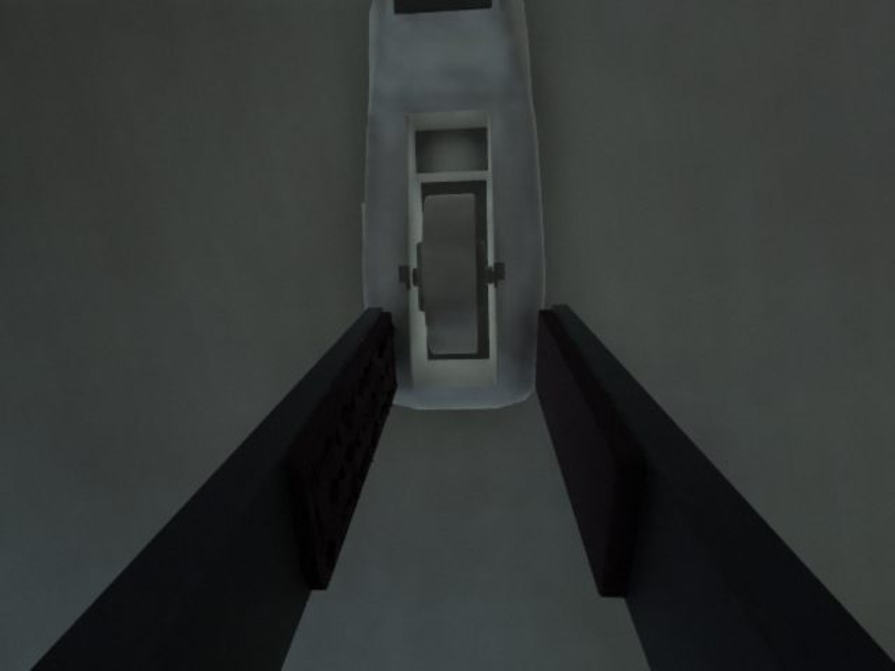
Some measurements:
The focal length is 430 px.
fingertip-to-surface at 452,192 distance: 63 millimetres
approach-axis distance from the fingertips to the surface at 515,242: 17 millimetres
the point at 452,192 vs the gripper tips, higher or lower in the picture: higher
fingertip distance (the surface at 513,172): 47 millimetres
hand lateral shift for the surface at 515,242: 11 millimetres to the right
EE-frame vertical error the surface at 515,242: 22 millimetres up
